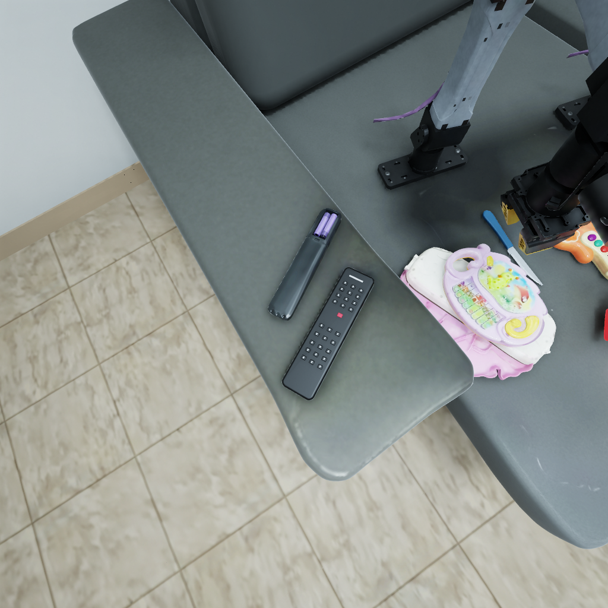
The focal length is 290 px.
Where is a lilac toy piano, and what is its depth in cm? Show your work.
Pixel: (506, 292)
Edges: (468, 328), (518, 266)
Apparent size = √((518 − 468)² + (328 − 266)²) = 80 px
True size ≈ 14.9 cm
Distance from the camera = focal length × true size ÷ apparent size = 290 × 14.9 ÷ 80 = 54.0 cm
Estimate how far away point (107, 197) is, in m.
1.25
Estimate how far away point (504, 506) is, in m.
0.85
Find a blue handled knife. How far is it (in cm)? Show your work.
Pixel: (489, 215)
Edges: (484, 211), (535, 282)
Apparent size = √((535 − 484)² + (282 − 211)²) = 87 px
True size ≈ 18.2 cm
Distance from the camera = focal length × true size ÷ apparent size = 290 × 18.2 ÷ 87 = 60.7 cm
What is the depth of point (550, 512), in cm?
48.6
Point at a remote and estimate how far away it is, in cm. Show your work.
Pixel: (307, 371)
Edges: (295, 393), (360, 271)
Apparent size = √((360 − 295)² + (393 − 271)²) = 138 px
True size ≈ 19.9 cm
Distance from the camera = focal length × true size ÷ apparent size = 290 × 19.9 ÷ 138 = 41.8 cm
